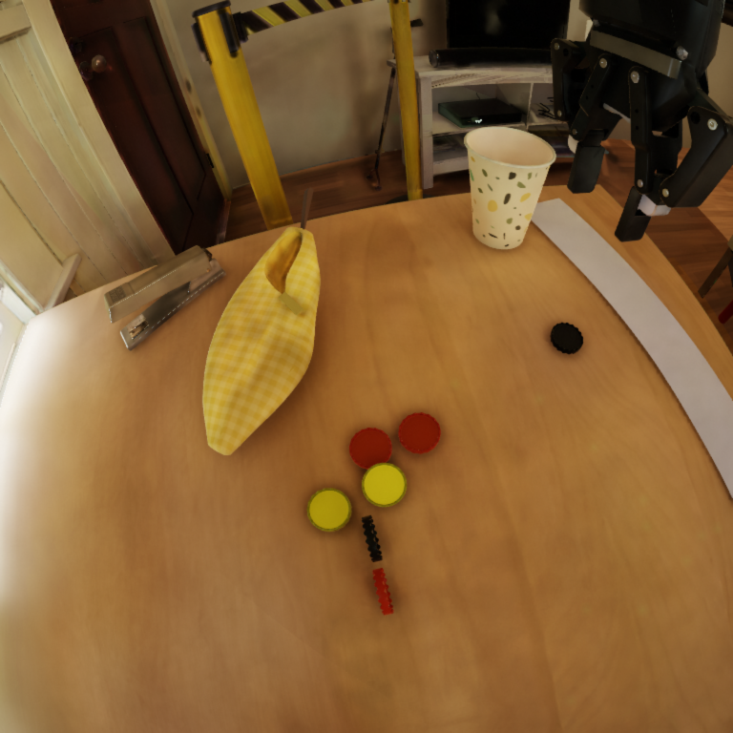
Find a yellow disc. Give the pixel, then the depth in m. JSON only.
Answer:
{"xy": [377, 484], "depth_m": 0.253}

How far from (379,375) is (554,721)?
30.5cm

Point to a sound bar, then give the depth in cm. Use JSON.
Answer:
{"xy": [494, 55], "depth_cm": 115.4}

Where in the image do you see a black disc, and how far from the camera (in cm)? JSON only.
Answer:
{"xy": [558, 336], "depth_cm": 30.2}

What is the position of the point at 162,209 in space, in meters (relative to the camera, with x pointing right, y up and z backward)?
(-0.702, 0.541, -1.087)

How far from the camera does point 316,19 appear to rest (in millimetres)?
1211

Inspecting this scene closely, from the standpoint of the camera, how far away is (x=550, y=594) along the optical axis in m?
0.203

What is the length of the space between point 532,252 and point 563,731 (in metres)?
0.436

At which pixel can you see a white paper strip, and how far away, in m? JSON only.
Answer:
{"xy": [657, 338], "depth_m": 0.291}

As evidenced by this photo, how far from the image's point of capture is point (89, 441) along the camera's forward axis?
0.304 meters

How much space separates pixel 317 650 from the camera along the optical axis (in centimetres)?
20.2

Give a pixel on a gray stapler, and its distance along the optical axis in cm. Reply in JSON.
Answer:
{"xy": [168, 276], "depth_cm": 34.6}

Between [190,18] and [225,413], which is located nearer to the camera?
[225,413]

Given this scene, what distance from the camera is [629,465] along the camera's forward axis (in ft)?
0.785

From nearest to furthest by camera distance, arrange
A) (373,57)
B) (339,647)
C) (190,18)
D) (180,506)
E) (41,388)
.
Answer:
(339,647), (180,506), (41,388), (190,18), (373,57)

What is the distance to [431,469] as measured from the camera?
262mm

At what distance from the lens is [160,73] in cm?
104.1

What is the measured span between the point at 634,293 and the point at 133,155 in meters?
1.291

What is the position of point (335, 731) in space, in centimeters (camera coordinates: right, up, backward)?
(-2.1, -24.5, -16.7)

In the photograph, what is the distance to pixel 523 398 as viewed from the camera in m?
0.282

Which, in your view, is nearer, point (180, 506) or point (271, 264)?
point (180, 506)

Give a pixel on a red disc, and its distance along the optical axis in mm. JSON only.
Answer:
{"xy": [425, 428], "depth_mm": 275}

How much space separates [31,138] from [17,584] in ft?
2.519
